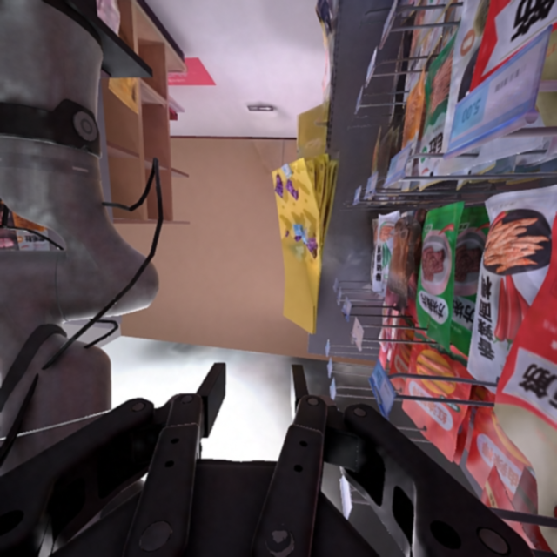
what's the forward distance to the green snack packets at x=434, y=278 from the fingertips along the gripper's axis
[1] 58 cm
[2] 32 cm

[2] 32 cm

Relative to the gripper's current aim, how far over and up or down is the spot at pixel x=36, y=207?
[1] right 29 cm, up 13 cm
[2] left 29 cm, down 13 cm
[3] right 29 cm, down 13 cm
[4] left 29 cm, up 13 cm

[4] left 29 cm, up 13 cm

Distance of the spot at pixel x=61, y=209 from the gripper fingertips?
[1] 77 cm
[2] 24 cm
[3] 35 cm
[4] 52 cm

[3] 35 cm

lateral delta fingertips to the green snack packets at x=434, y=278
[1] left 30 cm
[2] right 30 cm

[2] right 30 cm

The spot at pixel x=77, y=231: left or right of the hand?
[1] right
[2] left

[2] left

